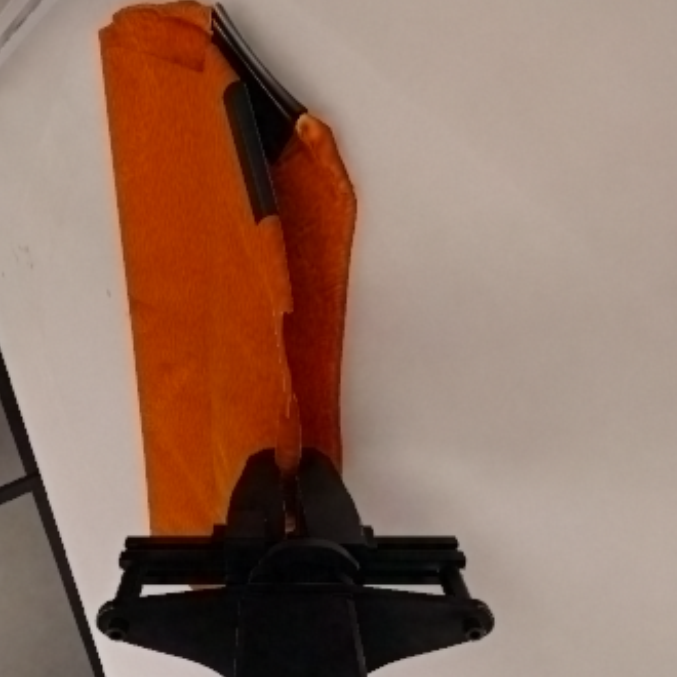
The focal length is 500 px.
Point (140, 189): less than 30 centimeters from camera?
Yes
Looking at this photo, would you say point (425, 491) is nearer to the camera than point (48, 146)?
Yes
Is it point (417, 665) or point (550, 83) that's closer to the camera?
point (550, 83)
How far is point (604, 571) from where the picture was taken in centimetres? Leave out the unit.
15.3
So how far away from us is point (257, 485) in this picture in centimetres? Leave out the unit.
15.3
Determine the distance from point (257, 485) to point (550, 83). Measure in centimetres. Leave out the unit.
13.2
